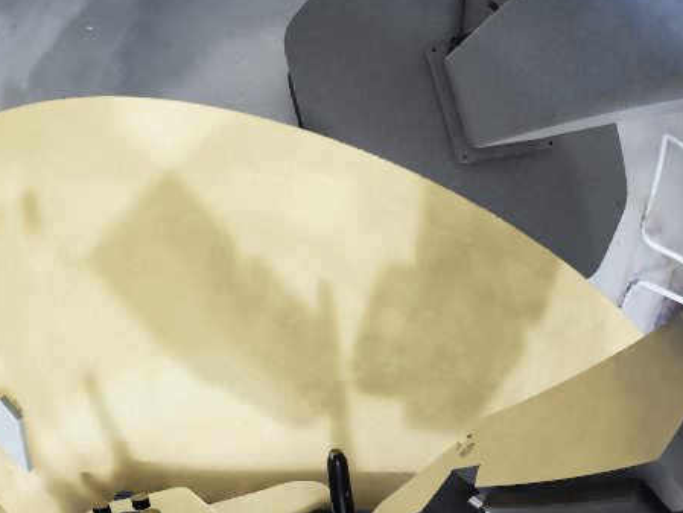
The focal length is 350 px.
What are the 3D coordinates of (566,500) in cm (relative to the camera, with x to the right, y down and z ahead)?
(2.5, 2.7, 2.7)

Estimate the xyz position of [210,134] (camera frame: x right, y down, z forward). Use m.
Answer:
(-0.031, -0.029, 0.077)

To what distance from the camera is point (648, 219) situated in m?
0.993

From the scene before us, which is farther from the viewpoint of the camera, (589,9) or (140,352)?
(589,9)

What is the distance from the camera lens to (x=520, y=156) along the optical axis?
1.540ft

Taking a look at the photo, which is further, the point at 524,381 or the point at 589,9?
the point at 589,9

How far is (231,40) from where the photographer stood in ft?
2.562

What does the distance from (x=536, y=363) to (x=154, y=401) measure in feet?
0.383

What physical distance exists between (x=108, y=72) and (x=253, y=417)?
108.2 centimetres

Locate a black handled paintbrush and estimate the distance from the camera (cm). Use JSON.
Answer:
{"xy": [335, 469], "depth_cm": 6.0}

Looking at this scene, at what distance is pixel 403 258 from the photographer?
86 millimetres

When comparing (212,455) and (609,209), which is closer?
(212,455)

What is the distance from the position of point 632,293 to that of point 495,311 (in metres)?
1.436

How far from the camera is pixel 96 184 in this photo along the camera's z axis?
75mm

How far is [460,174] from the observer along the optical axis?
1.522 feet

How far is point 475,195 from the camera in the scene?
47.0cm

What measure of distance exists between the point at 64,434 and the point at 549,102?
15.42 inches

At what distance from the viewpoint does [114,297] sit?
79 mm
